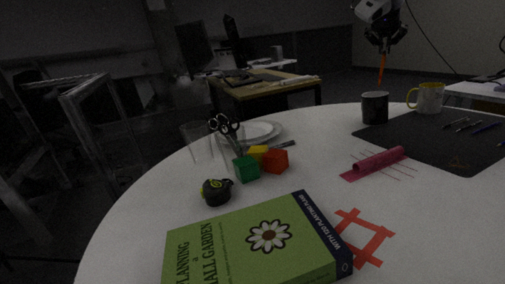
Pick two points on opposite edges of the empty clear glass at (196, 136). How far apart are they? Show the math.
Real size ≈ 13.6 cm
Endpoints: (192, 121), (206, 165)
Size in the image = √((206 - 192)² + (165 - 121)²) = 46 px
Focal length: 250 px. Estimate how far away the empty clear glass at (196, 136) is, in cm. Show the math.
Depth = focal length · real size / size in the image = 250 · 13.6 / 46 = 73.9 cm
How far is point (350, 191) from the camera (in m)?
0.553
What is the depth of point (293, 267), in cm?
34.0
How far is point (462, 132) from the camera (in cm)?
74.6
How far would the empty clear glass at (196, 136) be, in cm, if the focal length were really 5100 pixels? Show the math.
Depth = focal length · real size / size in the image = 5100 · 13.6 / 46 = 1507.8 cm
